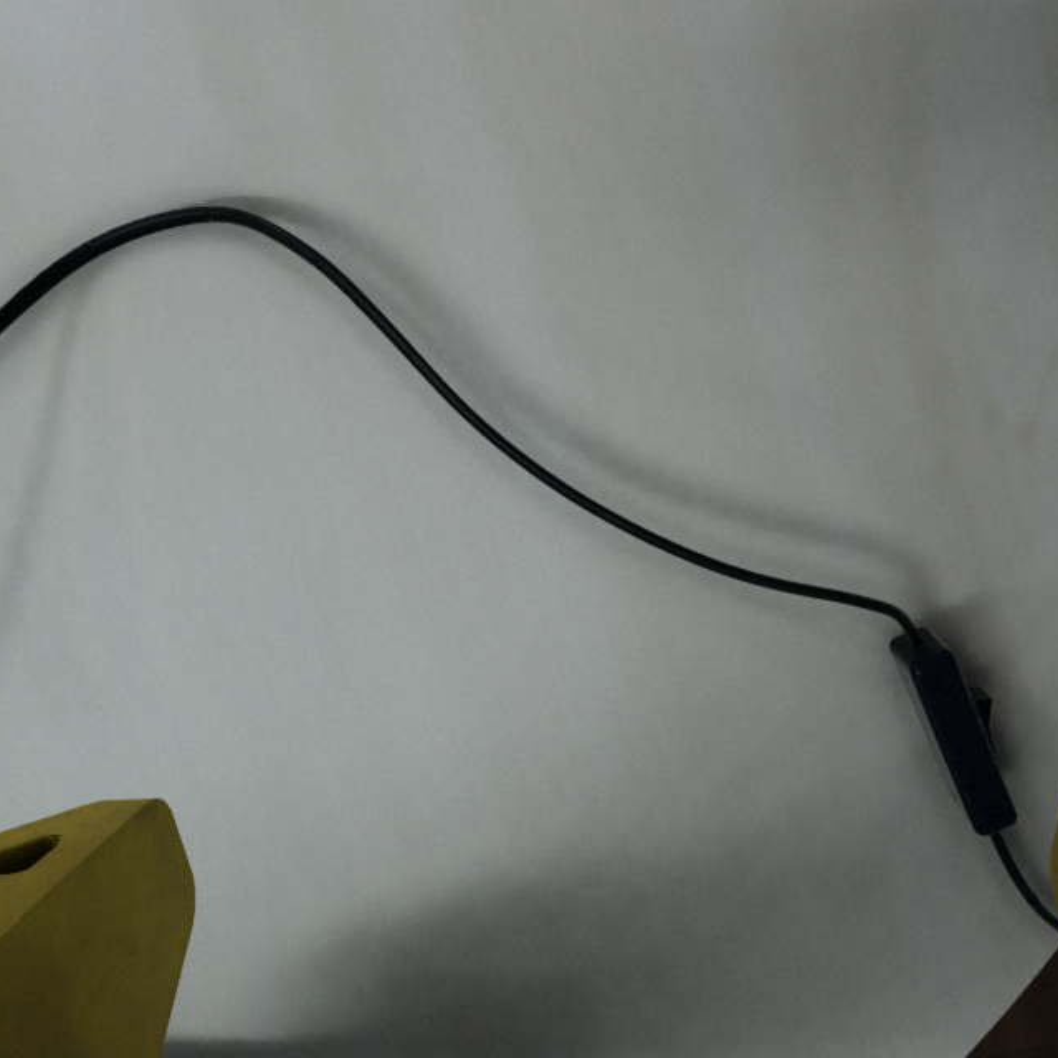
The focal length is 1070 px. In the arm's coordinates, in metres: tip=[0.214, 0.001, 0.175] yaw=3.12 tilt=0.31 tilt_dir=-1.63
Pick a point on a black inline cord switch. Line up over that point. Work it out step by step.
Black inline cord switch: pixel (948, 708)
Where the gripper would land: (594, 444)
Gap right in the picture ≈ 0.098 m
Gap up in the picture ≈ -0.076 m
Picture right, in the arm's axes = (cos(yaw), sin(yaw)) = (cos(3.12), sin(3.12)) = (-1.000, 0.022)
Picture up, in the arm's axes = (-sin(yaw), cos(yaw)) = (-0.022, -1.000)
Move = gap right × picture right + gap up × picture up = 0.098 × (-1.000, 0.022) + (-0.076) × (-0.022, -1.000) = (-0.096, 0.078) m
Target = tip + move = (0.214, 0.001) + (-0.096, 0.078) = (0.118, 0.079) m
Distance to move = √((-0.096)² + 0.078²) = 0.124 m
Lined up before moving (within 0.02 m)? 0.124 ≥ 0.02, so no
